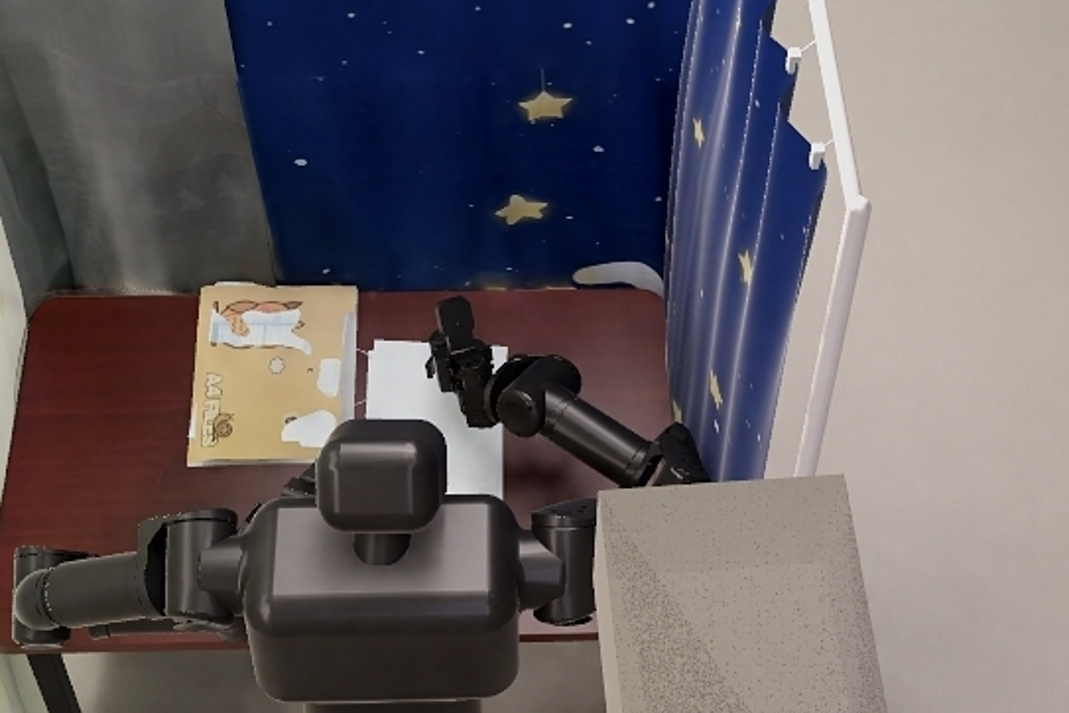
1. Teleop here, how wide is the tan folder at <247, 394> so I can set the jaws? Reply in plain English.
That'd be about 0.24 metres.
